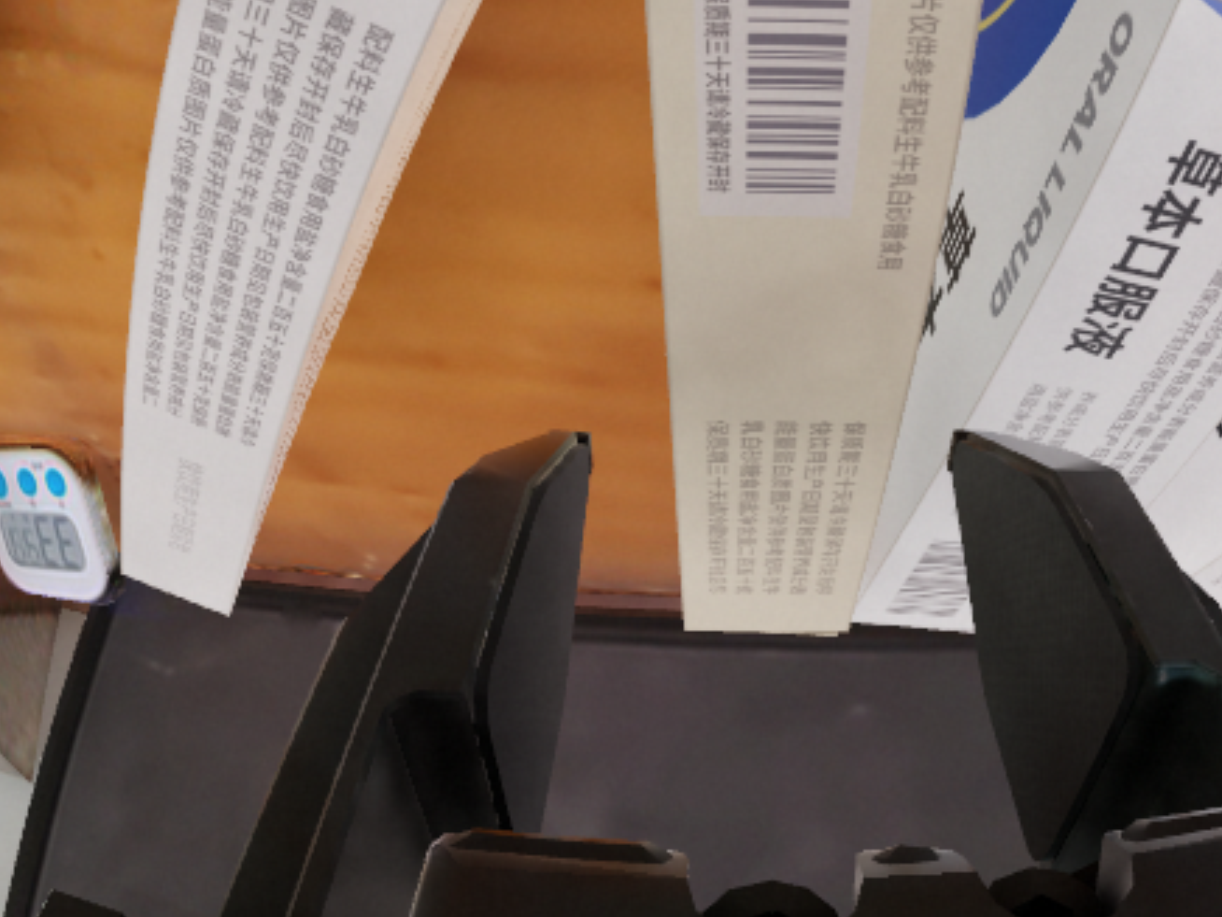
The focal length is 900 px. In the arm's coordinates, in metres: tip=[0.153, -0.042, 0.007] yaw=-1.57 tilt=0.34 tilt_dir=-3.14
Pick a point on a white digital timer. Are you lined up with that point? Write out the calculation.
White digital timer: at (23, 486)
Spot straight below the gripper: (780, 392)
Offset right in the image: about -0.287 m
Offset up in the image: about -0.154 m
Image right, in the arm's axes = (cos(yaw), sin(yaw)) = (cos(-1.57), sin(-1.57)) = (0.001, -1.000)
Image up, in the arm's axes = (-sin(yaw), cos(yaw)) = (1.000, 0.001)
Move = offset right * image right + offset up * image up = -0.287 * (0.001, -1.000) + (-0.154) * (1.000, 0.001) = (-0.154, 0.287) m
New position = tip + move = (0.153, -0.042) + (-0.154, 0.287) = (-0.001, 0.245) m
Length of the move = sqrt((-0.154)^2 + 0.287^2) = 0.326 m
Lined up (within 0.02 m)? 0.326 >= 0.02, so no
